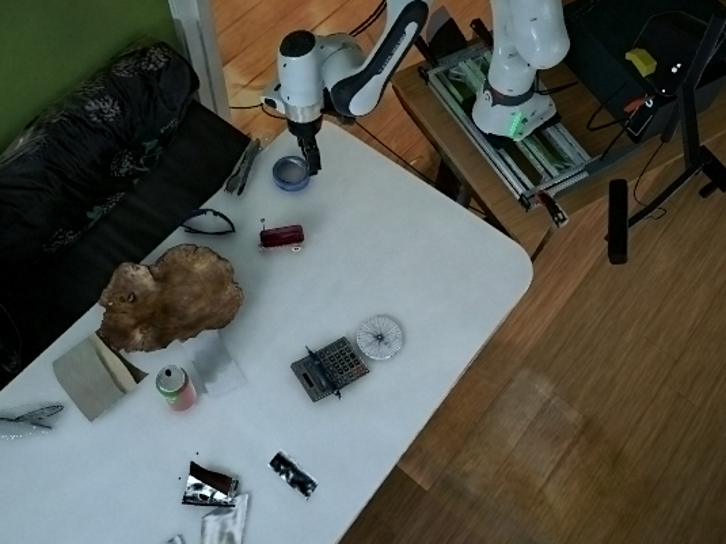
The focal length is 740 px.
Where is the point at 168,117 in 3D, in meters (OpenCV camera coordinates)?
(-0.557, -0.444, 2.129)

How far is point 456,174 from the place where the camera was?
196.7 centimetres

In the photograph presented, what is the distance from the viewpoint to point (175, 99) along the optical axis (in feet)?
6.88

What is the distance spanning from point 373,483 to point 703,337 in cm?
155.0

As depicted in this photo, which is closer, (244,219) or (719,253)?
(244,219)

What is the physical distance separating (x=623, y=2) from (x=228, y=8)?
1744mm

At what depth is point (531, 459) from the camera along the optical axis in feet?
7.56

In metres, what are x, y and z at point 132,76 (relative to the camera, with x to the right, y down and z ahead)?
(-0.628, -0.532, 2.021)

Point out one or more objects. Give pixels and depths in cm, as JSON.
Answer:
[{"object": "clear plastic packet", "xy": [40, 425], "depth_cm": 154.5}, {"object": "floral bolster cushion", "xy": [120, 133], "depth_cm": 204.7}, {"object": "brown wooden bowl", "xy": [194, 289], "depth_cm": 170.1}, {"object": "blue tape roll", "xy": [300, 186], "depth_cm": 185.2}]

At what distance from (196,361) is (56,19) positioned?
0.94 meters

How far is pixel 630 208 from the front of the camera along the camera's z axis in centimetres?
276.7

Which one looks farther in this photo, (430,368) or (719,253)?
(719,253)

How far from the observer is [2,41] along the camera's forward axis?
1772 millimetres

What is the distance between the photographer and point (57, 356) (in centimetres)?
162.9

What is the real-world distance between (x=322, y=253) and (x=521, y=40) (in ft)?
2.17

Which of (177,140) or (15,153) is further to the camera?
(177,140)

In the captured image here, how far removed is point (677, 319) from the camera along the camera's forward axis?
2561 millimetres

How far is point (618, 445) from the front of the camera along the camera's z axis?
92.05 inches
